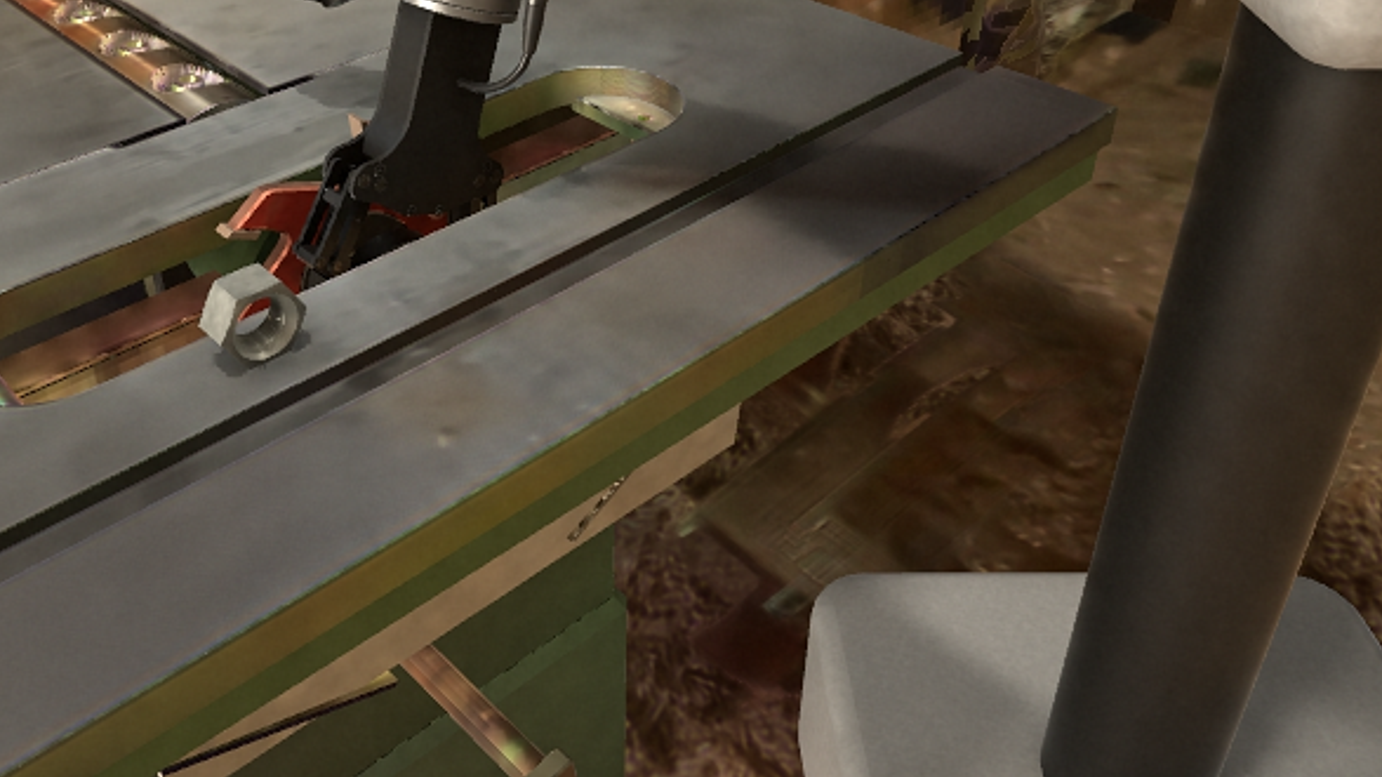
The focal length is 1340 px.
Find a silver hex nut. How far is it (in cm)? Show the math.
Position in the image: (288, 309)
Opposite edges: (214, 282), (291, 348)
Size in the image = √((291 - 214)² + (348 - 282)²) = 101 px
Physical size ≈ 4.1 cm
Distance = focal length · physical size / size in the image = 1340 · 4.1 / 101 = 54.4 cm
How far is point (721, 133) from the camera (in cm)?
67.6
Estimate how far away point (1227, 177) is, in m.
0.794
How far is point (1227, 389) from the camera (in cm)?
83.9
